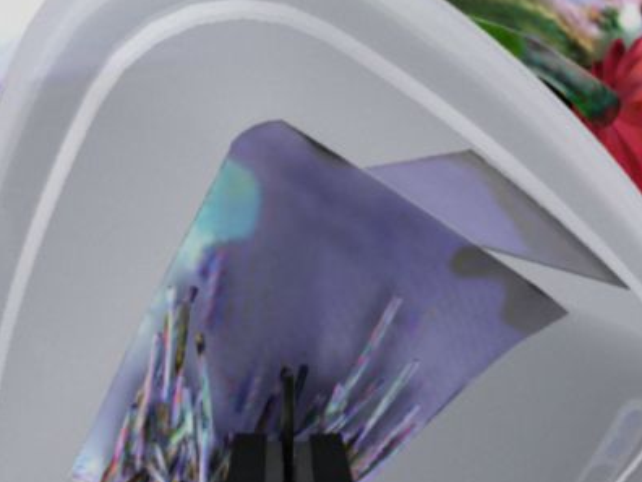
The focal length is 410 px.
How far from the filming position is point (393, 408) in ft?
0.355

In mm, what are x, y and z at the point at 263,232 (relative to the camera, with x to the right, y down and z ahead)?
(-13, -2, 90)

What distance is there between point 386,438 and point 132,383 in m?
0.071

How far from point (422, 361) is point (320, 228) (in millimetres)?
47

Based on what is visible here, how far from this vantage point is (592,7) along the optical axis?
0.089 metres

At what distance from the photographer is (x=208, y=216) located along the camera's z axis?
3.41 inches

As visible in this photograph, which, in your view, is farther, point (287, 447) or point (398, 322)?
point (398, 322)

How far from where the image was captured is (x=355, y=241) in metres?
0.092

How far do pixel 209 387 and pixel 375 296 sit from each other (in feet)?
0.159

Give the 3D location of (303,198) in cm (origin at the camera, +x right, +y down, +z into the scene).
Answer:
(-0.4, -0.9, 8.7)

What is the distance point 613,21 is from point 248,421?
160 mm

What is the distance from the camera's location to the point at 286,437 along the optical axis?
0.077 metres

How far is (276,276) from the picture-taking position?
94 millimetres

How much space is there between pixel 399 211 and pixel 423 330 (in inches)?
1.46

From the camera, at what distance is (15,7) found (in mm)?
71

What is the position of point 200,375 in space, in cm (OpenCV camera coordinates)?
(-3.0, 3.4, 9.6)

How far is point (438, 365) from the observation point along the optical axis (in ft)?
0.347

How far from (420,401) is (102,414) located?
9.1cm

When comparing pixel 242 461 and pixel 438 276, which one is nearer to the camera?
pixel 242 461

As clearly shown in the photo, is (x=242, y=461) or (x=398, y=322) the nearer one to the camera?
(x=242, y=461)

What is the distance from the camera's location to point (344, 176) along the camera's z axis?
80 mm
